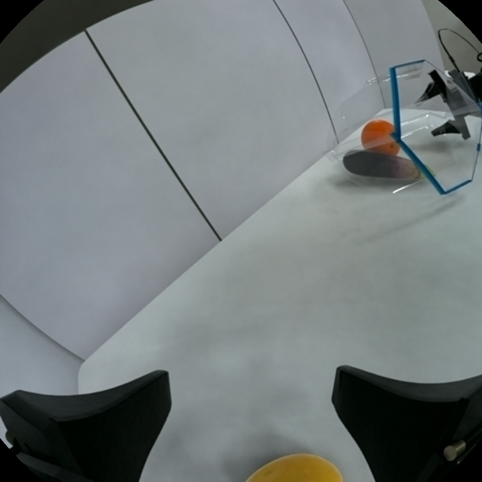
For alignment with the clear zip bag at pixel (398, 132), how should the TCP move across and up or down in its own frame?
Answer: 169 millimetres right and 198 millimetres up
For alignment with the point at (221, 391), how should the TCP move across and up or down in its own frame?
Answer: 27 millimetres left and 78 millimetres down
For alignment with the point at (18, 243), how should the TCP move across and up or down in its own frame?
Answer: 365 millimetres left and 80 millimetres up
If the end effector travels 160 millimetres straight along where it's pointed, does it stop short of the clear zip bag at pixel (398, 132)?
Answer: no
